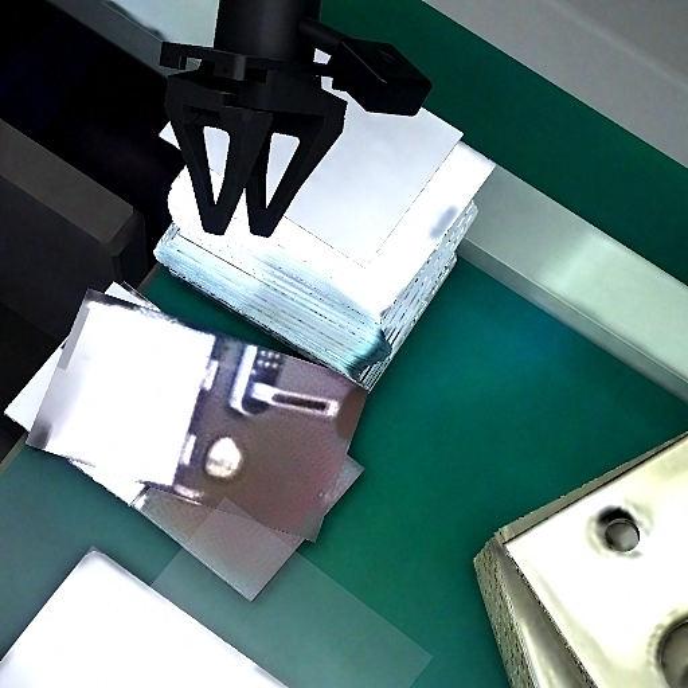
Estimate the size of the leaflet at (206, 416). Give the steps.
True size ~ 19.5 cm
Endpoints: (56, 365), (343, 463)
Size in the image = sqrt((343 - 56)**2 + (463 - 365)**2) = 303 px
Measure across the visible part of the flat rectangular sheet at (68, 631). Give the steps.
True size ~ 4.2 cm
Endpoints: (41, 610), (93, 651)
Size in the image = sqrt((93 - 41)**2 + (651 - 610)**2) = 66 px
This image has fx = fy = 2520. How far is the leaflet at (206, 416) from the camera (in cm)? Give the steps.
Depth = focal length * true size / size in the image = 2520 * 19.5 / 303 = 162.2 cm
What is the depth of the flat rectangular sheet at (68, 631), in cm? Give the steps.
Depth = focal length * true size / size in the image = 2520 * 4.2 / 66 = 160.4 cm
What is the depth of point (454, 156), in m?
1.560
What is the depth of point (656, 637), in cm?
148.7
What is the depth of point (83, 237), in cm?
203.8
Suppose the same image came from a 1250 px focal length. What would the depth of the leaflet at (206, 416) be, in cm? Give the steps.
Depth = focal length * true size / size in the image = 1250 * 19.5 / 303 = 80.4 cm
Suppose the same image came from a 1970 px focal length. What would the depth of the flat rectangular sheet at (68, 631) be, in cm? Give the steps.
Depth = focal length * true size / size in the image = 1970 * 4.2 / 66 = 125.4 cm
